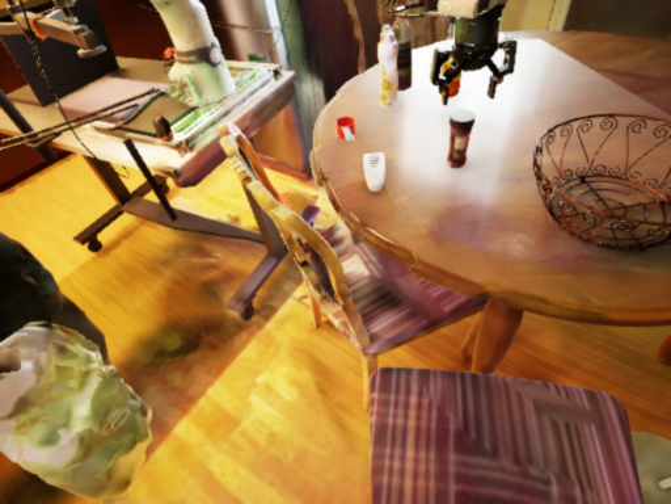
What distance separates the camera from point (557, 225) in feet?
2.241

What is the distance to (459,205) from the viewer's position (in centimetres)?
75.0

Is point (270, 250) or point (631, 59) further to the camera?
point (270, 250)

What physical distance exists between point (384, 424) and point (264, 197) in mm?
529

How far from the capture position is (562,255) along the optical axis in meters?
0.636

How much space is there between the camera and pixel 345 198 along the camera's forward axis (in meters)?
0.809

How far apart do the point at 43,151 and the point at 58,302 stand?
530mm

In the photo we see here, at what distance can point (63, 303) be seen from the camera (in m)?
1.004

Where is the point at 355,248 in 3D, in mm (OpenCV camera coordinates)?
(61, -10, 1093)

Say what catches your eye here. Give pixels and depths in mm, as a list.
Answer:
- wooden chair (355, 21): 1659 mm
- white spray bottle (391, 54): 940 mm
- red cup (347, 124): 987 mm
- white remote (378, 159): 850 mm
- wire basket (616, 114): 692 mm
- small jar (456, 146): 789 mm

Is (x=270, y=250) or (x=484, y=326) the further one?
(x=270, y=250)

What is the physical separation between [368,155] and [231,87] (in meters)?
0.524

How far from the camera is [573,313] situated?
569 mm

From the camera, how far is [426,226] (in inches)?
28.45

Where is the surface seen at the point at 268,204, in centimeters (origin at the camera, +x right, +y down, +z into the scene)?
(-10.7, -7.6, 58.2)

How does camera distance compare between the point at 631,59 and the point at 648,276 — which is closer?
the point at 648,276

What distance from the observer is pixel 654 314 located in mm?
550

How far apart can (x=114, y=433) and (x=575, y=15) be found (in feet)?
7.688
